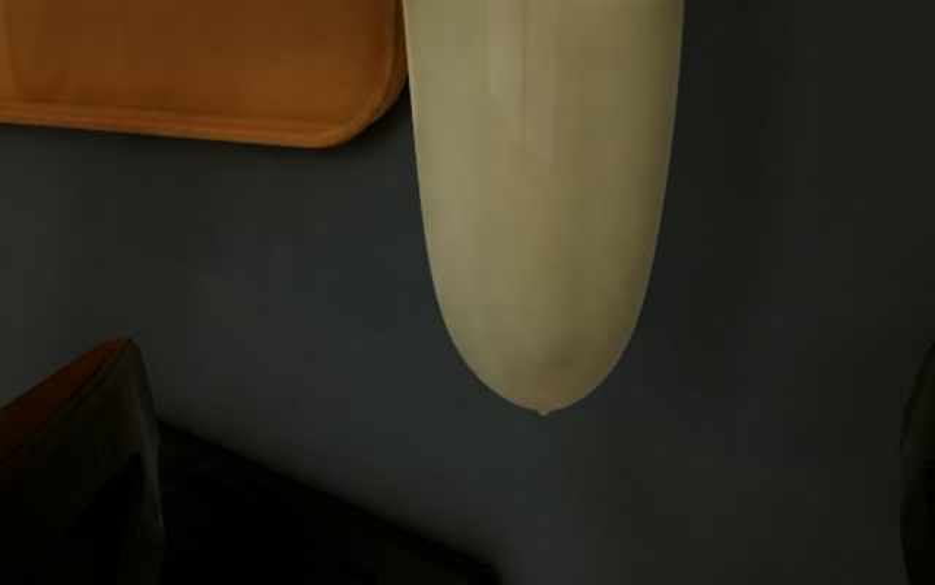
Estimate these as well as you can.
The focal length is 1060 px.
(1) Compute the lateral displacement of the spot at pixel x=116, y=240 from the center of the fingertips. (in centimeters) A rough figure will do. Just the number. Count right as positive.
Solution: -14
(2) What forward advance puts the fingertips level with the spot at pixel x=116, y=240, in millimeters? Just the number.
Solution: 244
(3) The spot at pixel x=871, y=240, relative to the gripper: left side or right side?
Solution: right
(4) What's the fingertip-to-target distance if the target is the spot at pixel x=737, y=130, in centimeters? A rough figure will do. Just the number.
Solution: 19
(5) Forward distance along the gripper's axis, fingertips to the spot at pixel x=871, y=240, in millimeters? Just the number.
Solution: 136
